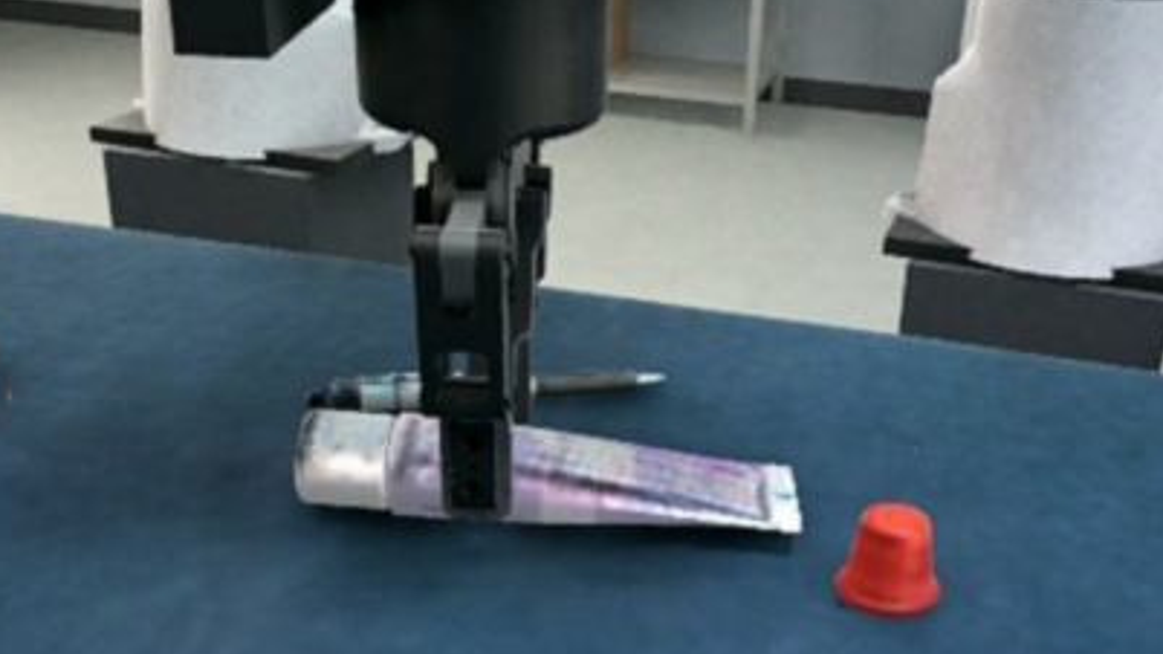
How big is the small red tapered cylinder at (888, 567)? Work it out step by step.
True size ≈ 3.6 cm
Edges: (888, 503), (888, 616)
Size in the image = 616 - 503 = 113 px
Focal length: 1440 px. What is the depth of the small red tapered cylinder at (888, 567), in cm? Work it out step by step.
Distance from the camera = focal length · true size / size in the image = 1440 · 3.6 / 113 = 45.9 cm
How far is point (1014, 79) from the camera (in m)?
0.744
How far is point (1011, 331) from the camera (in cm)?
77.7
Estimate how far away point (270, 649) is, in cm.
42.0
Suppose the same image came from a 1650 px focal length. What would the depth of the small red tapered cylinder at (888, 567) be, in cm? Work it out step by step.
Distance from the camera = focal length · true size / size in the image = 1650 · 3.6 / 113 = 52.6 cm
